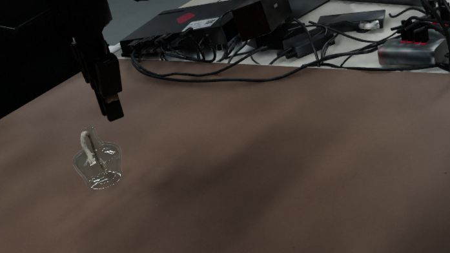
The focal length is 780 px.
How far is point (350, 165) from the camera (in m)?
1.079
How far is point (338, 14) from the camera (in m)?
1.607
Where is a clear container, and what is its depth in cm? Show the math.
Pixel: (97, 166)
Endpoints: (96, 131), (98, 189)
Size in pixels = sqrt((98 - 96)^2 + (189 - 131)^2) = 58 px
Physical size: about 9.0 cm
Distance from the camera = focal length * physical size / size in pixels = 780 * 9.0 / 58 = 121.0 cm
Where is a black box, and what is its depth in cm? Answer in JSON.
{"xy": [296, 44], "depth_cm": 150.8}
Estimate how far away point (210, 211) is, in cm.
106.6
